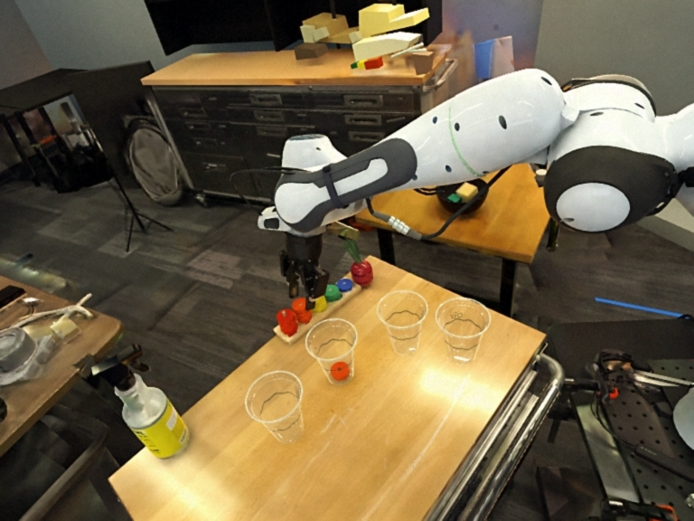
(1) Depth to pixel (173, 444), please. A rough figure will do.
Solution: About 73 centimetres
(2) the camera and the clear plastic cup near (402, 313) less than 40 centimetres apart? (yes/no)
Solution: No
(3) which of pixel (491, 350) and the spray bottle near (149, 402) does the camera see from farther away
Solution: Pixel (491, 350)
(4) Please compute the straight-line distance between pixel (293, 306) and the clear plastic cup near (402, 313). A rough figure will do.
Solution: About 23 centimetres
